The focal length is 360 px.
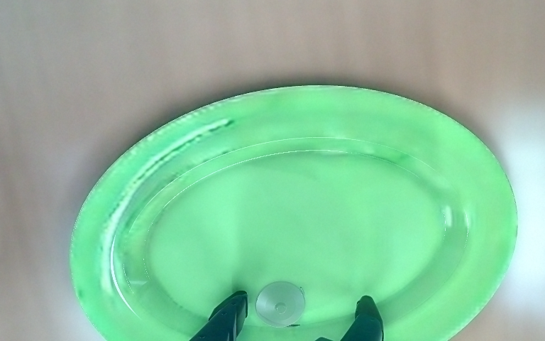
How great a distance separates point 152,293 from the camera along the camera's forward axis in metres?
0.188

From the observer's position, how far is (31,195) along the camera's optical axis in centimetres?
18.1

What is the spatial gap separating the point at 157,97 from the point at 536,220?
8.49 inches

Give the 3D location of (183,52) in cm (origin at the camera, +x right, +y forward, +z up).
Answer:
(-4.3, 17.3, 5.7)

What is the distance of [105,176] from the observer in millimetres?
165

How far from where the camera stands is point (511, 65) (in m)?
0.185

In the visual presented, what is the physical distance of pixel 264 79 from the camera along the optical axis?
178mm

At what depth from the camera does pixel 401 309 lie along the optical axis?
196mm

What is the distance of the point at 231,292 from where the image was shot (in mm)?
194

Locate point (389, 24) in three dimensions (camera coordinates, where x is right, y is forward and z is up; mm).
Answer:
(57, 177, 72)

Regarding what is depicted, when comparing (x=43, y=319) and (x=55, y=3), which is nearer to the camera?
(x=55, y=3)

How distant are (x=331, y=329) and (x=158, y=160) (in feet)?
0.424

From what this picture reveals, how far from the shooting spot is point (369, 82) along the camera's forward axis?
18.2cm

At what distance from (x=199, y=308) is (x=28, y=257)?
0.092 metres

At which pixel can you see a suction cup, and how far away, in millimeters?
[282, 307], 191 millimeters

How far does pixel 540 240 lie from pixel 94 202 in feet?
0.785

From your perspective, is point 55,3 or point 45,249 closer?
point 55,3

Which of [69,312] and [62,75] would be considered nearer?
[62,75]
